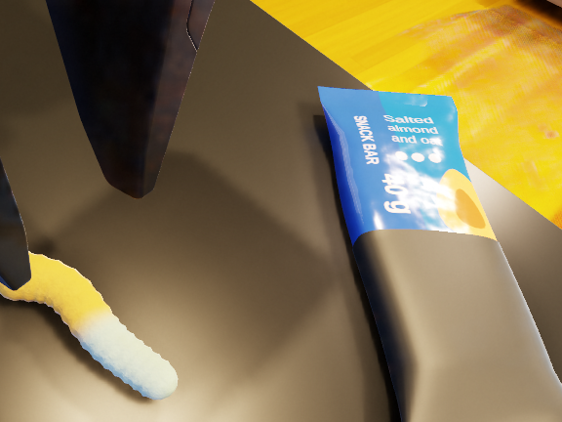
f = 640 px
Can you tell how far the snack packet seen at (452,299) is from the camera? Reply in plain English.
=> The snack packet seen at (452,299) appears at a camera distance of 16.5 cm.
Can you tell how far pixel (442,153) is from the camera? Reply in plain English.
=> Pixel (442,153) appears at a camera distance of 20.3 cm.
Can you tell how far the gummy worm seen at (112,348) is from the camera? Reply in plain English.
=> The gummy worm seen at (112,348) appears at a camera distance of 14.1 cm.
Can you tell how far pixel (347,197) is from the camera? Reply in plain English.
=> Pixel (347,197) appears at a camera distance of 19.0 cm.
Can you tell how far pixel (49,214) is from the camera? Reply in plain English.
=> Pixel (49,214) appears at a camera distance of 17.2 cm.
